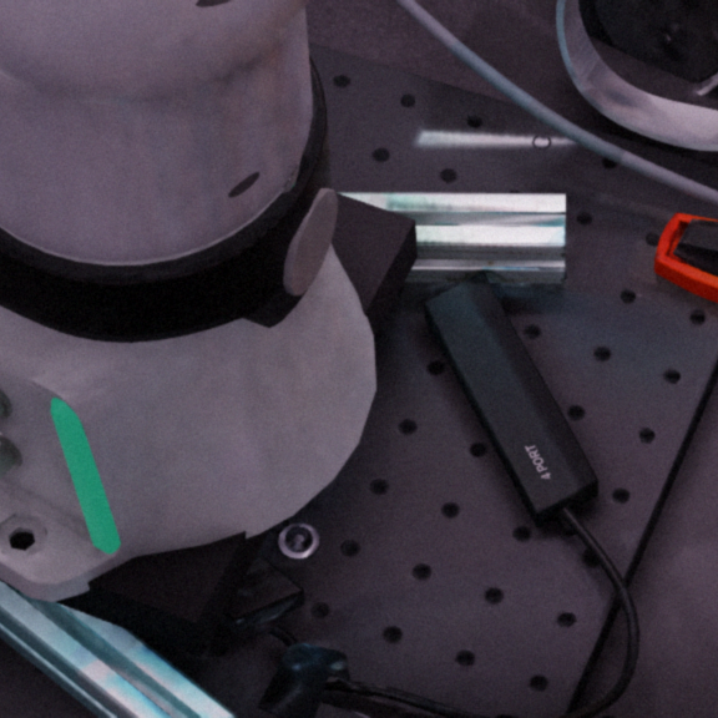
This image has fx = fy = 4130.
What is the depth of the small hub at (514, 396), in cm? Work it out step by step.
Actual size ≈ 2.6 cm
Endpoints: (477, 417), (544, 381)
Apparent size = √((544 − 477)² + (417 − 381)²) = 76 px
Distance from the camera = focal length × actual size ÷ apparent size = 4130 × 2.6 ÷ 76 = 141.3 cm
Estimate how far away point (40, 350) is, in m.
1.249
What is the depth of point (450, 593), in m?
1.352
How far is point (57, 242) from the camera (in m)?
1.206
